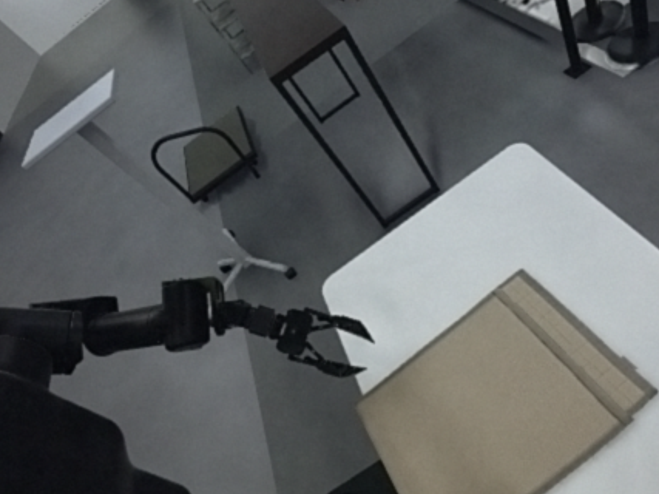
How far would I have to move to get from the tan rectangular sheet at [459, 394] to point [204, 490] in a straight line?
Options: 0.994 metres | 1.634 metres | 0.604 metres
Answer: 1.634 metres
depth from camera for the tan rectangular sheet at [459, 394]
Options: 0.833 metres | 4.169 metres | 1.425 metres | 2.437 metres
Answer: 0.833 metres
What is the distance between the camera and point [557, 125]?
Options: 2.155 metres | 3.155 metres
Answer: 2.155 metres
At what distance from the camera does point [133, 493] appear?
Options: 1.168 metres | 0.634 metres
Answer: 0.634 metres
